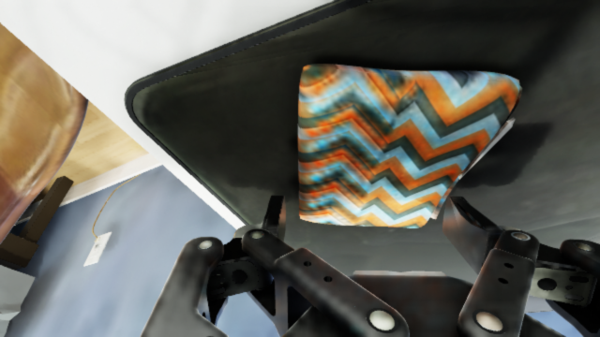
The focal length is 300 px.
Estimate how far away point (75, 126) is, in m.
0.434
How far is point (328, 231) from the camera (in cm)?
21.0
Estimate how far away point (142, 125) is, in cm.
13.2
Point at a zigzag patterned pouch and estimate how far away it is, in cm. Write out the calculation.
Location: (351, 139)
Edges: (298, 142), (487, 151)
Apparent size = √((487 - 298)² + (151 - 142)²) = 189 px
Real size ≈ 8.2 cm
Depth = focal length · real size / apparent size = 300 · 8.2 / 189 = 13.0 cm
